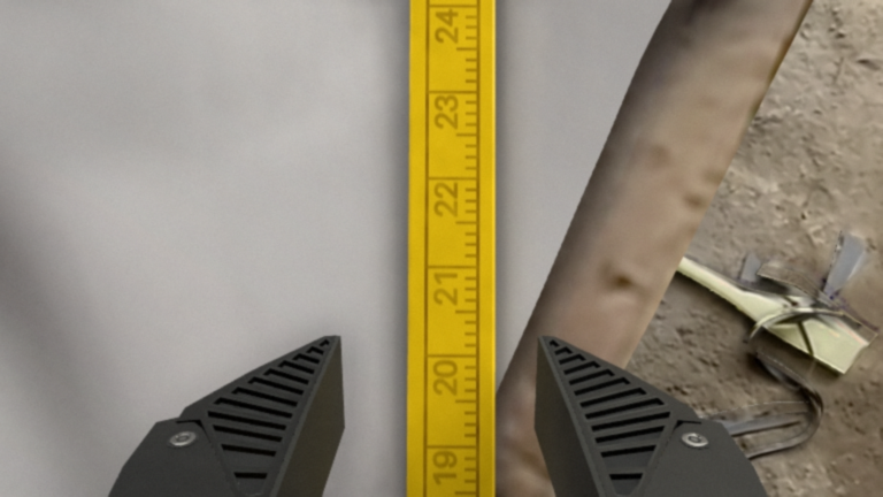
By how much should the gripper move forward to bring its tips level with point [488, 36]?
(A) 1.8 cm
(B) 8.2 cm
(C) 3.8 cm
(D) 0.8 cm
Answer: (C)
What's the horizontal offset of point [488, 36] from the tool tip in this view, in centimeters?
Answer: right 1.4 cm
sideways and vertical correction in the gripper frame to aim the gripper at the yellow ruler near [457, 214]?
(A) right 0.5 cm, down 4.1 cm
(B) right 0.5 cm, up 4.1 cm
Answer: (B)
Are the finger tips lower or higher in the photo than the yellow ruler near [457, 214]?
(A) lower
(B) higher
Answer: (A)
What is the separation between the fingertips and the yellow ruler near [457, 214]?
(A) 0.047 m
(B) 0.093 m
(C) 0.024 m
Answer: (A)
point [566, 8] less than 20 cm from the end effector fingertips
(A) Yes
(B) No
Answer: (A)
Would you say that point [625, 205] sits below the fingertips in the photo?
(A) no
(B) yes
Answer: (A)
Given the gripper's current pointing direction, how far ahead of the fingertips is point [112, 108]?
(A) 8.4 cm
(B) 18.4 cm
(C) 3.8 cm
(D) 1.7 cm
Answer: (C)
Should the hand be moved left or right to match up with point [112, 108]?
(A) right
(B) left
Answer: (B)
